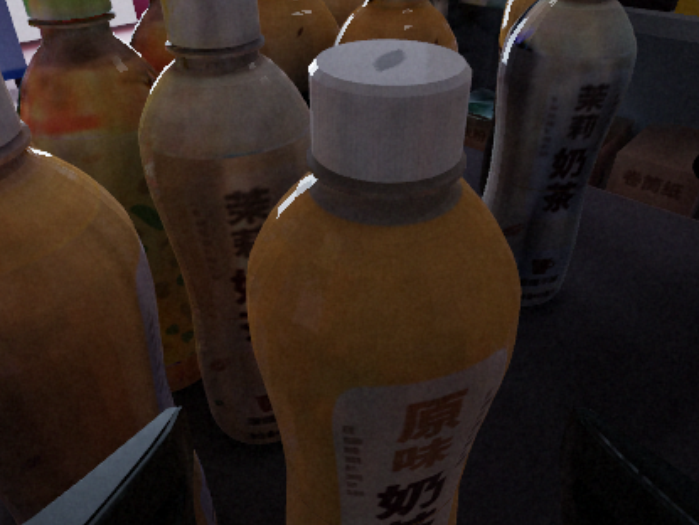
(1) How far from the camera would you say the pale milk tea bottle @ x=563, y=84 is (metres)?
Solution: 0.259 metres.
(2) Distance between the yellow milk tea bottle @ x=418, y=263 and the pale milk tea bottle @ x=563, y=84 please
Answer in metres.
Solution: 0.203 metres.
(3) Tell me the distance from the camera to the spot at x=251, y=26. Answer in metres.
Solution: 0.169 metres.
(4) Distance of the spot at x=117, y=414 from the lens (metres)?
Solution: 0.142 metres.
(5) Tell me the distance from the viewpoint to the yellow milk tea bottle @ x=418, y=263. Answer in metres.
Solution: 0.101 metres.
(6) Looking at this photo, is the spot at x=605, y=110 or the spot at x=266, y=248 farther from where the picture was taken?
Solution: The spot at x=605, y=110.
